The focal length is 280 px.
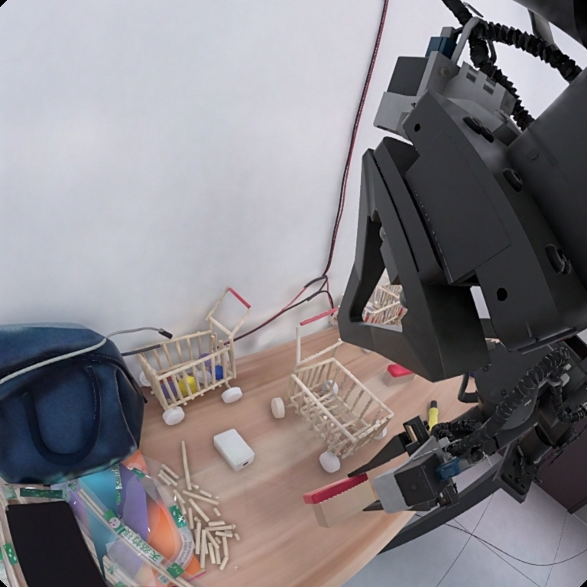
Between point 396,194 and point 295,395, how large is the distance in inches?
14.86

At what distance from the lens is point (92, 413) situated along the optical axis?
0.777 ft

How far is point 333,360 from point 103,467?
0.351 m

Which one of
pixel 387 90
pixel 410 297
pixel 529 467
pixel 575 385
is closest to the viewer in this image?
pixel 410 297

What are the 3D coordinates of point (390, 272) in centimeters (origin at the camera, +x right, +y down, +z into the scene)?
(2.6, -0.6, 7.3)

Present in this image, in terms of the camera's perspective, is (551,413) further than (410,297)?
Yes

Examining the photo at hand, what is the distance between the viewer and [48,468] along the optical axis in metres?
0.194

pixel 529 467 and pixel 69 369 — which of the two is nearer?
pixel 69 369

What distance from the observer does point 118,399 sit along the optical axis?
25.6cm

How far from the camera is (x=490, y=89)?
75 mm

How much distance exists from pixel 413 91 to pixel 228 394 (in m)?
0.405

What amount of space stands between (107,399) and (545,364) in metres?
0.369

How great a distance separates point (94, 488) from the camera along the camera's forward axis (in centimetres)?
21.8

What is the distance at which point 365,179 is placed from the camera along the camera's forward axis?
0.080 m

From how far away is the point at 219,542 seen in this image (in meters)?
0.218

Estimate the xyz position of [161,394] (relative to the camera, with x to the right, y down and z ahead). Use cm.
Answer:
(-16.9, 12.9, 32.0)

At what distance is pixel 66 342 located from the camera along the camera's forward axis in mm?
227

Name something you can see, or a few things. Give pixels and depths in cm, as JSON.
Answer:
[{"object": "coloured sheets", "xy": [107, 497], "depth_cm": 21.6}, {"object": "red-topped block", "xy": [325, 507], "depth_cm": 20.9}, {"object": "black phone", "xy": [64, 517], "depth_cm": 16.6}, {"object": "packaging", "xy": [144, 511], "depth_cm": 21.7}, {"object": "stick cart", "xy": [378, 432], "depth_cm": 36.1}]
